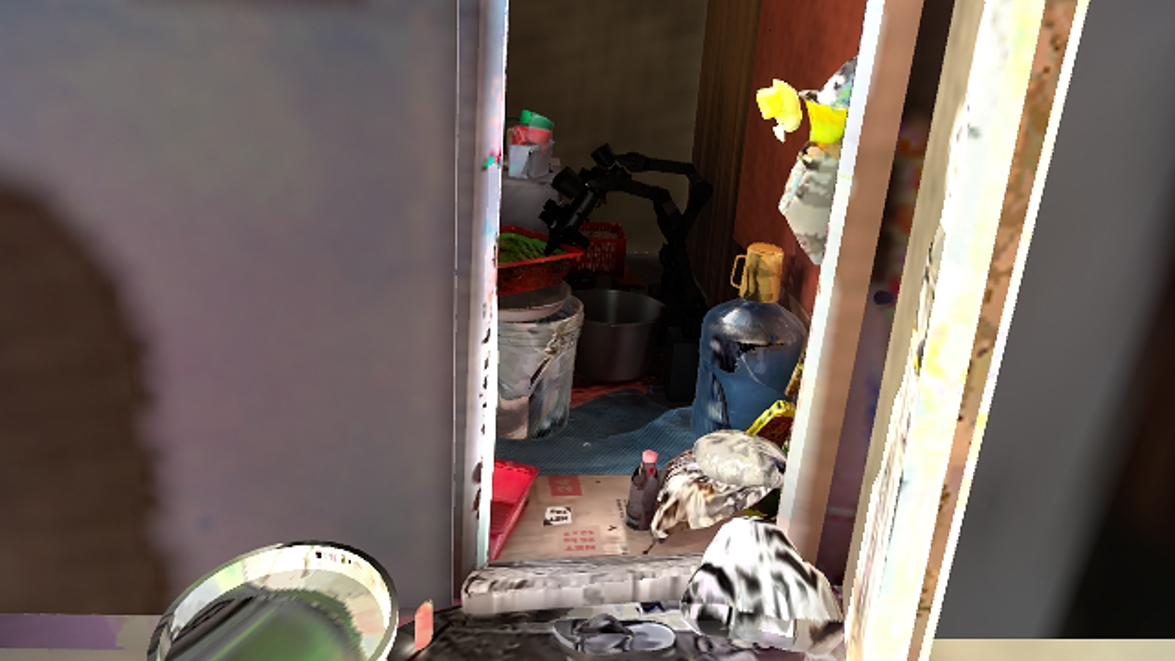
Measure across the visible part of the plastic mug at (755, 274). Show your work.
Physical size ≈ 14.8 cm
Endpoints: (753, 300), (759, 242)
Size in pixels = sqrt((759 - 753)^2 + (300 - 242)^2) = 58 px
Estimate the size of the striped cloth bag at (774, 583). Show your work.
Physical size ≈ 24.1 cm
Endpoints: (695, 570), (833, 594)
Size in pixels = sqrt((833 - 695)^2 + (594 - 570)^2) = 140 px
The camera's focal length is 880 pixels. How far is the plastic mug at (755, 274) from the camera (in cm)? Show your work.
Depth = focal length * physical size / size in pixels = 880 * 14.8 / 58 = 224.6 cm
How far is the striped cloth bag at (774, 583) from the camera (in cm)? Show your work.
Depth = focal length * physical size / size in pixels = 880 * 24.1 / 140 = 151.5 cm
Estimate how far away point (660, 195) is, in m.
2.376
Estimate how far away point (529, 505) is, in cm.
200.9
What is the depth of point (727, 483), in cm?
187.2
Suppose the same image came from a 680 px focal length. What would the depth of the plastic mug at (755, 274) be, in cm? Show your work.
Depth = focal length * physical size / size in pixels = 680 * 14.8 / 58 = 173.5 cm
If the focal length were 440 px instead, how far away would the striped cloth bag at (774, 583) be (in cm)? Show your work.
Depth = focal length * physical size / size in pixels = 440 * 24.1 / 140 = 75.7 cm
